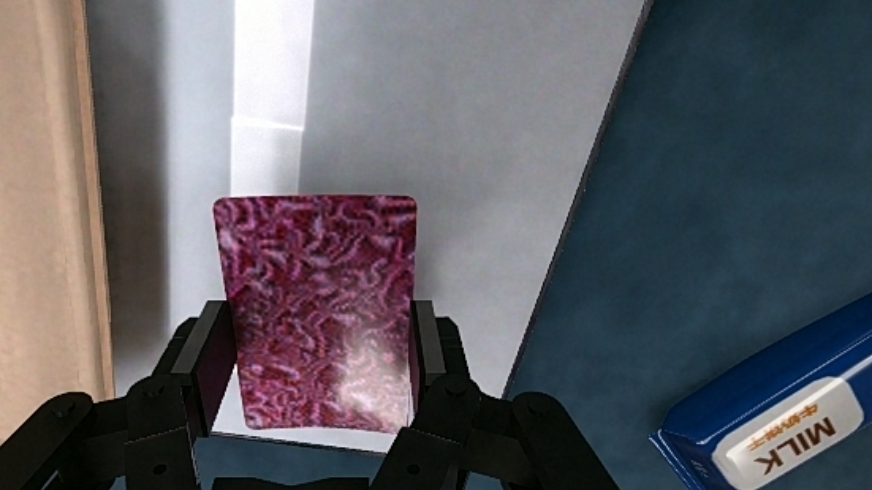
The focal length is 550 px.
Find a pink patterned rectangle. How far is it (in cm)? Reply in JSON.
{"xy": [295, 302], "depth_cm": 17.0}
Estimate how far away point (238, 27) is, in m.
0.176
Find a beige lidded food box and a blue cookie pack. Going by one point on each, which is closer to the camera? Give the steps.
Beige lidded food box: at (76, 11), depth ≈ 13.5 cm
Blue cookie pack: at (785, 386), depth ≈ 22.4 cm
Depths: 13.5 < 22.4
Closer to the camera: beige lidded food box
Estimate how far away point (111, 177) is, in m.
0.200
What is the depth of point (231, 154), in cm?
19.5
